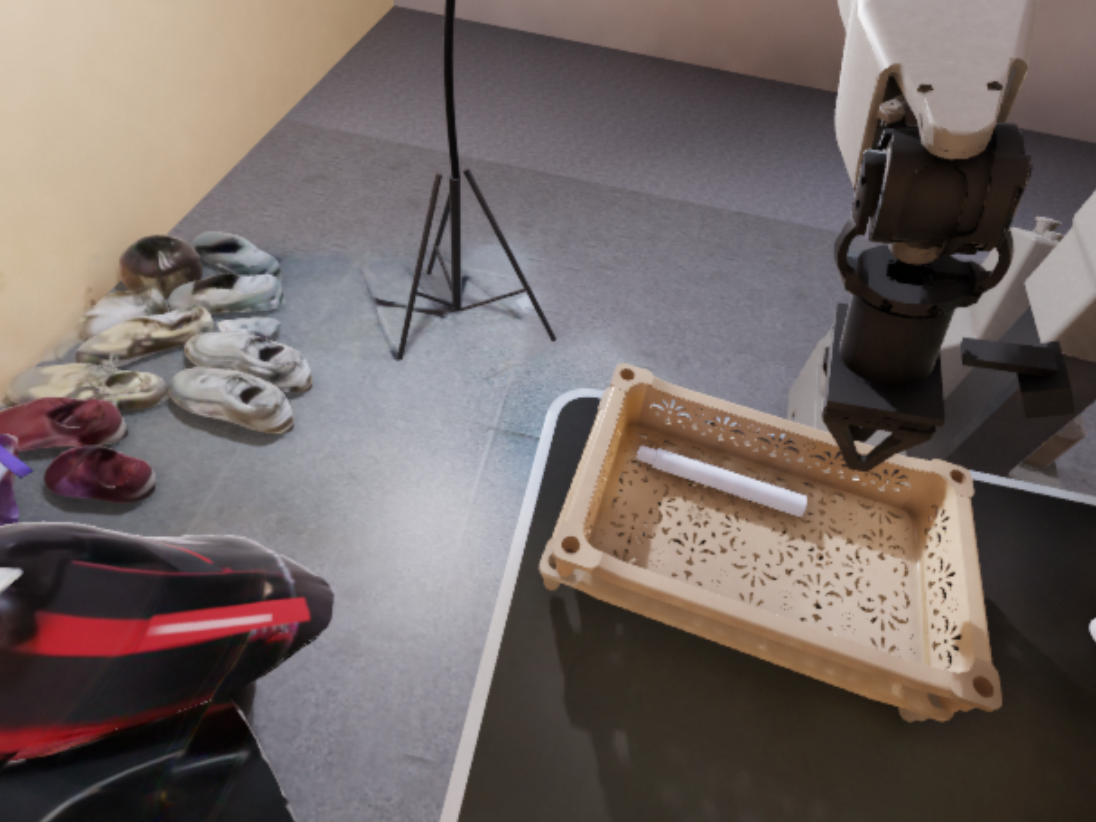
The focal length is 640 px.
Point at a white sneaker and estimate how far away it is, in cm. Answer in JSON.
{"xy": [244, 392], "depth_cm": 141.5}
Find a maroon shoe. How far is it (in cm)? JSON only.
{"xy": [116, 477], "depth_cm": 130.1}
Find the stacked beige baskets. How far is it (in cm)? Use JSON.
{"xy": [631, 385], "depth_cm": 57.4}
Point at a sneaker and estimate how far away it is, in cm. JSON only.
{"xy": [230, 295], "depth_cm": 160.2}
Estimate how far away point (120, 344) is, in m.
1.480
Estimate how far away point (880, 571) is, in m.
0.537
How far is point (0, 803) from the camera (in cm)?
59.5
